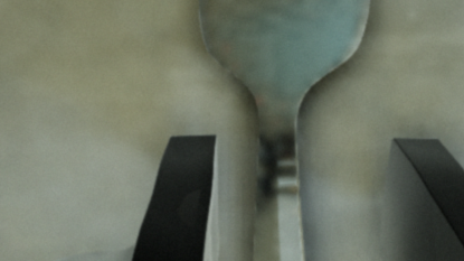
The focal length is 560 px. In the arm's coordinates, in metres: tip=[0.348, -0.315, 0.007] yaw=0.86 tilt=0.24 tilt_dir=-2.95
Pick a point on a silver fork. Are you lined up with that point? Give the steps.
Silver fork: at (259, 27)
Where the gripper would land: (305, 158)
Gap right in the image: about -0.008 m
Gap up in the image: about 0.025 m
Image right, in the arm's axes = (cos(yaw), sin(yaw)) = (cos(0.86), sin(0.86)) = (0.652, 0.758)
Image up, in the arm's axes = (-sin(yaw), cos(yaw)) = (-0.758, 0.652)
Move = gap right * image right + gap up * image up = -0.008 * (0.652, 0.758) + 0.025 * (-0.758, 0.652) = (-0.024, 0.010) m
Goal = tip + move = (0.348, -0.315) + (-0.024, 0.010) = (0.324, -0.305) m
Length of the move = sqrt((-0.024)^2 + 0.010^2) = 0.026 m
Lined up (within 0.02 m)? 0.026 >= 0.02, so no
